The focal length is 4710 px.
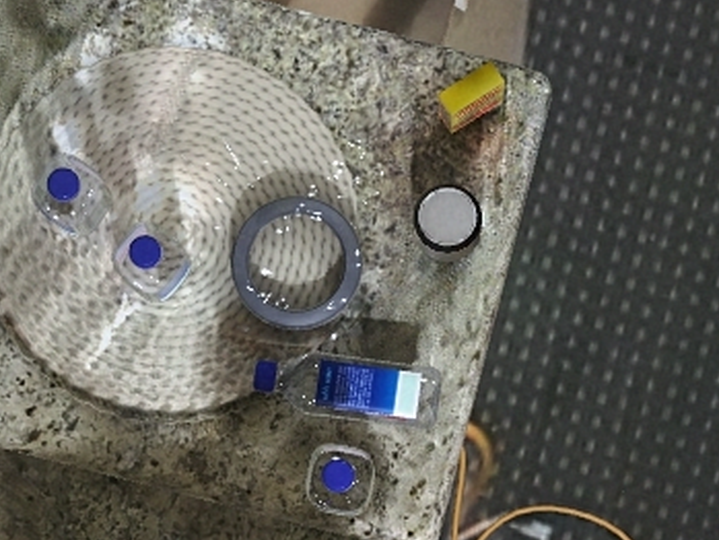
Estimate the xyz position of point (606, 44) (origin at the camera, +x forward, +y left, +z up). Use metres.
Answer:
(5.595, -0.294, 0.268)

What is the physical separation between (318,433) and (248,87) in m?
0.346

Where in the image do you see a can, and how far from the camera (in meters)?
(435, 213), 4.485 meters

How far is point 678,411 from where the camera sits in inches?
218.68

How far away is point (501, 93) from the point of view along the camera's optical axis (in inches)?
179.00

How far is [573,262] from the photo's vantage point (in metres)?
5.572

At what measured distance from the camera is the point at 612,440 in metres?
5.553

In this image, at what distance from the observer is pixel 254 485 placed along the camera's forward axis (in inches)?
180.51

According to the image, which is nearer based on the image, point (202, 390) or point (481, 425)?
point (202, 390)

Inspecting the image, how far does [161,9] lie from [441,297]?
1.298ft

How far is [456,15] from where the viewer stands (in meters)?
5.601

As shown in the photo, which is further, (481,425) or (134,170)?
(481,425)

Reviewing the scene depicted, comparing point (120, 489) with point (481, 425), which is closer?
point (120, 489)

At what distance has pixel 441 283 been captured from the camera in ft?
15.088

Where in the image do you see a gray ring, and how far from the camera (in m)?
[272, 196], 4.562 m

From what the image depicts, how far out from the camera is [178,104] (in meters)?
4.616

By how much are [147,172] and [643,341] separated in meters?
1.111

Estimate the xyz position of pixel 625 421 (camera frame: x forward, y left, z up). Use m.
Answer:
(5.555, -0.313, -0.178)

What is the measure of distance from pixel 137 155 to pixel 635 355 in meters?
1.115
